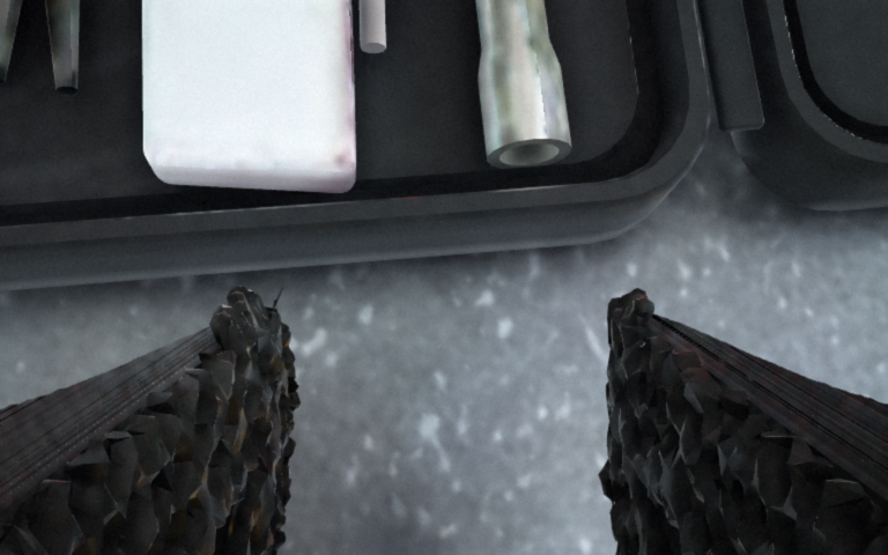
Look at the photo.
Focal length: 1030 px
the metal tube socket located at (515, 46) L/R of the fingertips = right
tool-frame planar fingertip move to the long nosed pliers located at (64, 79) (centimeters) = left by 6.7, up by 0.2
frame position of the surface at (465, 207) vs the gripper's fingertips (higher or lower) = higher
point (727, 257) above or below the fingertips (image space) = above
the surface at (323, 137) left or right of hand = left
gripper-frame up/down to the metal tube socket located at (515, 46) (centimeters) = up by 0.7
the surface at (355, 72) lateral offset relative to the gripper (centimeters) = left by 1.7
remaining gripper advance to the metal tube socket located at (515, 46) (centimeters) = 8.9
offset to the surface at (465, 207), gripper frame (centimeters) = right by 0.4, down by 1.7, forward by 7.4
